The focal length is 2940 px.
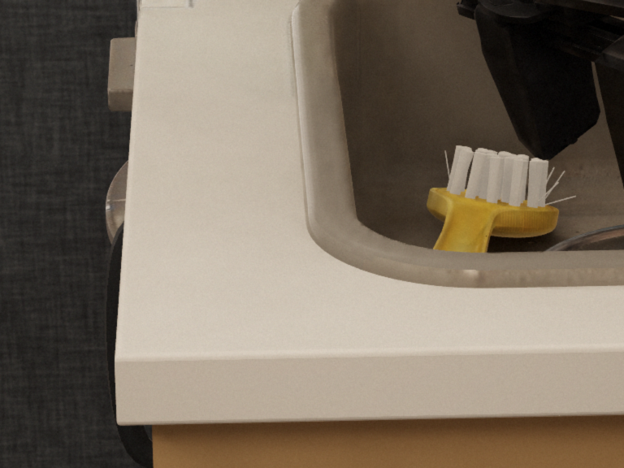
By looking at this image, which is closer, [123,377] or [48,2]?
[123,377]

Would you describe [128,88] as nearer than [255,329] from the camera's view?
No

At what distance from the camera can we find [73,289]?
1.480 m

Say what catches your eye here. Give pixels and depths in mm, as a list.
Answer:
- yellow brush (504, 200): 902 mm

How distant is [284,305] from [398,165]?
250mm

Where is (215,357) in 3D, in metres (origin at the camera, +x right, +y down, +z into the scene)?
(-0.022, 0.029, 0.683)

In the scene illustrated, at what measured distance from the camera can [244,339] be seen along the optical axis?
27.18 inches

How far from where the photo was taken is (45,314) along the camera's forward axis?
1.485 meters

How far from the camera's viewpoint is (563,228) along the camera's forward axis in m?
0.921

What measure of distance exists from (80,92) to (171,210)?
0.682 metres

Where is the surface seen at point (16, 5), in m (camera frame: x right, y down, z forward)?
(-0.143, -0.111, 1.423)

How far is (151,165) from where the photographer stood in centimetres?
79.6

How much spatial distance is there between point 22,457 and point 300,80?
2.306 ft

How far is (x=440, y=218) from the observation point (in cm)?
89.8

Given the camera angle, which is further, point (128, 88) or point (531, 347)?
point (128, 88)

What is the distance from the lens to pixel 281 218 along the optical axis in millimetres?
759

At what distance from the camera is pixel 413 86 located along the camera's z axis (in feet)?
3.094

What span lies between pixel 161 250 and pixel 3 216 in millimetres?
733
